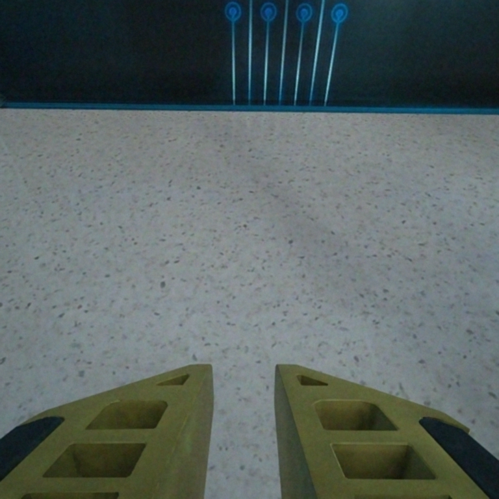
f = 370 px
**Question:** how far ahead along the gripper direction is the spot at (277,472)
Use centimetres.
**Answer:** 4.6

**Question:** For the gripper to line up with the spot at (277,472), what vertical move in the gripper frame is needed, in centimetres?
**Answer:** 9.5 down

**Question:** is it lined up with the spot at (413,262) within 5 centimetres or not
Return a boolean.
**Answer:** False

**Question:** So how far away from us is the spot at (384,169) in this picture, in centimetres?
**Answer:** 34.1

